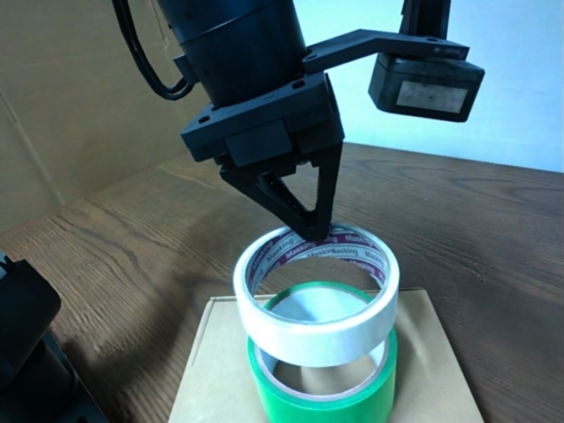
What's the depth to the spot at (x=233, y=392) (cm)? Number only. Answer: 22.7
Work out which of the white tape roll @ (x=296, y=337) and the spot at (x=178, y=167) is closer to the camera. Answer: white tape roll @ (x=296, y=337)
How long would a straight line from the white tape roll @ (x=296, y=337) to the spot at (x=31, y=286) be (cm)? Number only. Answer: 23.9
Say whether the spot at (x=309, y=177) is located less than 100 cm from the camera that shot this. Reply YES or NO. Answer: YES
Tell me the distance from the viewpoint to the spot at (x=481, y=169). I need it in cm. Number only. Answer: 65.0
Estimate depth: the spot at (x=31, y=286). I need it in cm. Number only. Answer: 26.5
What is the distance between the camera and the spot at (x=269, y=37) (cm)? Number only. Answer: 13.9
